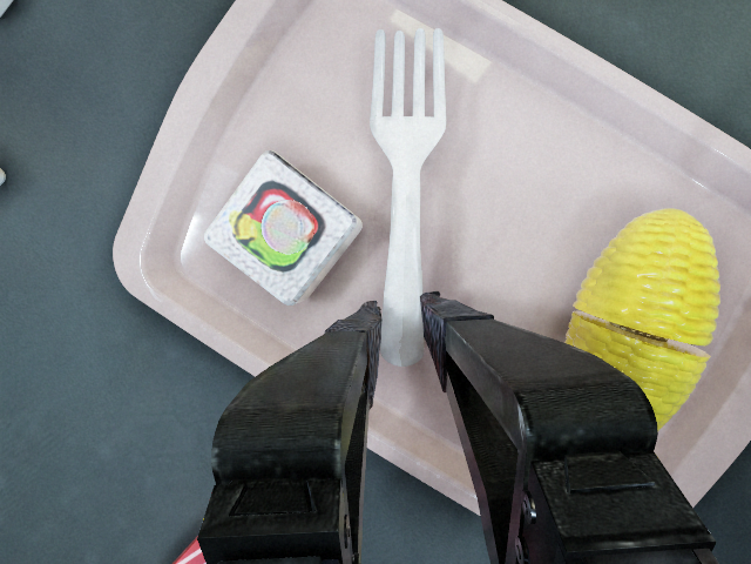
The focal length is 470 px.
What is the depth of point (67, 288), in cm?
18.3
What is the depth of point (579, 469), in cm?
7.1
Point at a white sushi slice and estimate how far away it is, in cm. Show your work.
Location: (293, 221)
Endpoints: (234, 192), (331, 267)
Apparent size = sqrt((331 - 234)**2 + (267 - 192)**2) = 123 px
True size ~ 3.9 cm
Distance from the camera = focal length * true size / apparent size = 470 * 3.9 / 123 = 14.9 cm
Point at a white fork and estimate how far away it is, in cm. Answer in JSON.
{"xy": [400, 323], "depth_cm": 14.8}
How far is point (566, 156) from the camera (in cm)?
16.7
